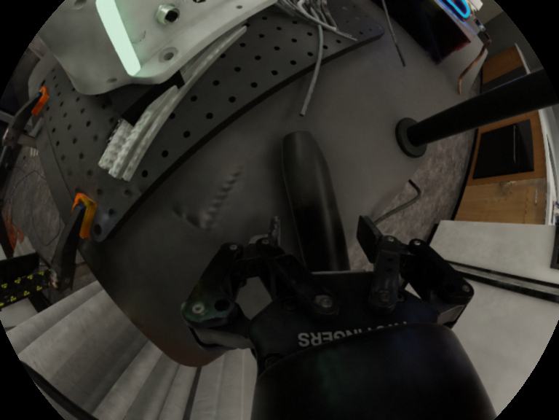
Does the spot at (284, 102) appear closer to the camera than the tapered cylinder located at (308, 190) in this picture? no
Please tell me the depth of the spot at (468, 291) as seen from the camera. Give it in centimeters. 6.6 centimeters
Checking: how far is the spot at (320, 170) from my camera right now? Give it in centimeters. 15.2 centimeters
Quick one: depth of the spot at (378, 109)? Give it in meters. 0.205 meters
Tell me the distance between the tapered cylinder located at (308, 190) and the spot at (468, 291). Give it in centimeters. 12.4 centimeters
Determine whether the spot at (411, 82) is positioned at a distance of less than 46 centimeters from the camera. yes
